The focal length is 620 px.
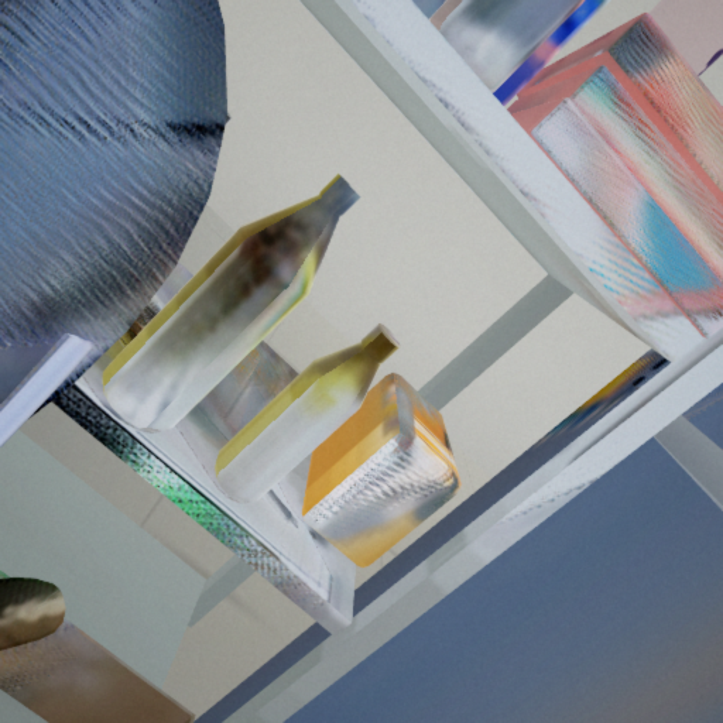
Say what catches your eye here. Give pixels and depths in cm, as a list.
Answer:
- bottle [253, 256]: 46.7 cm
- orange packet [367, 468]: 58.8 cm

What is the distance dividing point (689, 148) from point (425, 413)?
0.36 meters

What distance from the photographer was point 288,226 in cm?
47.3

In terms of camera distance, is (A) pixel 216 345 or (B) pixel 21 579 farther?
(B) pixel 21 579

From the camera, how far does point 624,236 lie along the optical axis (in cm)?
44.8

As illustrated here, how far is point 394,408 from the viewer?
2.060 feet

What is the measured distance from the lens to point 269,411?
1.782ft

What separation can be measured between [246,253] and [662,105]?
0.32 m

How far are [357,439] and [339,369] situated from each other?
5.48 inches

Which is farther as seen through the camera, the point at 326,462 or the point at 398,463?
the point at 326,462

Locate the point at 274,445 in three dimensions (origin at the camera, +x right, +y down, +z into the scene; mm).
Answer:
(-74, 72, 530)

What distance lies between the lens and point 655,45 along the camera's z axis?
426 mm

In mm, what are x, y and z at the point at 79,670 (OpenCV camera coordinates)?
(-295, 323, 651)

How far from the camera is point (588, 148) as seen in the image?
16.94 inches

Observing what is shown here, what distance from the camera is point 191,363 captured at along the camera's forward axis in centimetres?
49.3

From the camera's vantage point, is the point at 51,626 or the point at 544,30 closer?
the point at 544,30

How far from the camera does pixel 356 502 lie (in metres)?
0.60

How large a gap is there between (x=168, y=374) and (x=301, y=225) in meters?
0.16
